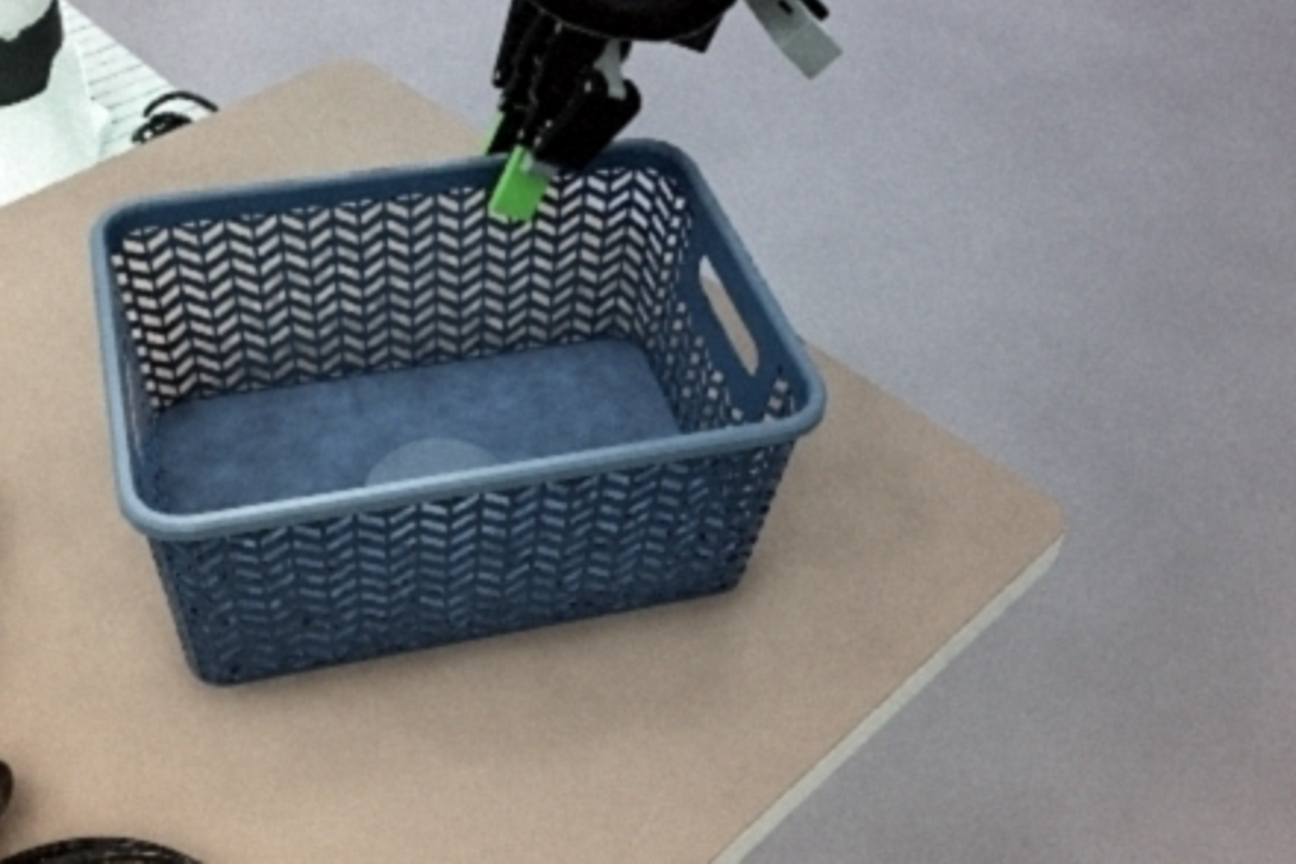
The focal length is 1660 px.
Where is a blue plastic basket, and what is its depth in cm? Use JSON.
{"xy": [568, 477], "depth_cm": 69.3}
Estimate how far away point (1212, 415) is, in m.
2.247
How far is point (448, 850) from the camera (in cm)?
69.5
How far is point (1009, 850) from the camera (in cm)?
172.3
